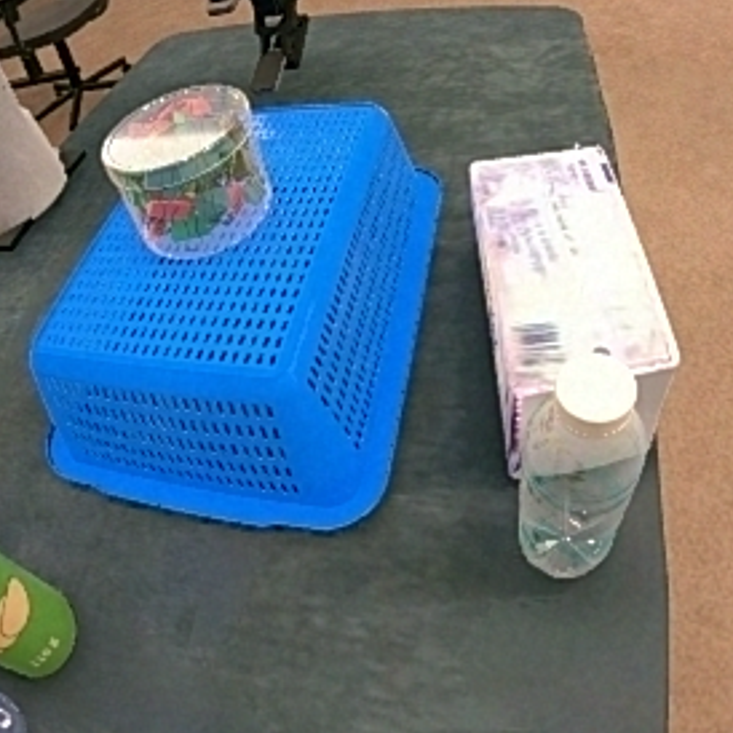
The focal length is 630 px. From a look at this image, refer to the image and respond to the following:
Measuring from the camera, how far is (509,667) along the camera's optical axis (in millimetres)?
308

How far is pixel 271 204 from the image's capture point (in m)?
0.413

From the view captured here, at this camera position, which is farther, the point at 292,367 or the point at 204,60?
the point at 204,60

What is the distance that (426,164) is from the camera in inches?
22.49

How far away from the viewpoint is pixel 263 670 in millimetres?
331

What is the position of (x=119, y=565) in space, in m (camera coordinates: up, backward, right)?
(-0.134, -0.384, -0.165)

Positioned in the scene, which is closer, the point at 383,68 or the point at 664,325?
the point at 664,325

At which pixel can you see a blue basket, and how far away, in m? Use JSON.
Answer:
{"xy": [349, 472], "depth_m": 0.375}

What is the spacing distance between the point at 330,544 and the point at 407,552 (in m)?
0.047

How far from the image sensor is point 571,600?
1.057 ft

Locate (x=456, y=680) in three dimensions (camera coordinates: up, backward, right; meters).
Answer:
(-0.171, -0.310, 0.043)

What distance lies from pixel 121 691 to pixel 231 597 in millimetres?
95

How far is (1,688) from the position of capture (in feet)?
1.116

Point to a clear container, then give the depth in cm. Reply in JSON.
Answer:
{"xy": [204, 199], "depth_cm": 35.3}

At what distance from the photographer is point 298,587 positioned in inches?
14.11

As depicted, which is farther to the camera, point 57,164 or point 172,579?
point 57,164

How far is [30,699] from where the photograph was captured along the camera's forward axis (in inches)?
13.17

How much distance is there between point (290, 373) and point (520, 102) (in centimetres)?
44.9

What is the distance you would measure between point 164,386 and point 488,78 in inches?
20.51

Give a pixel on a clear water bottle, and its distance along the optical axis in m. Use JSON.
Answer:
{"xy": [581, 501], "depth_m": 0.235}
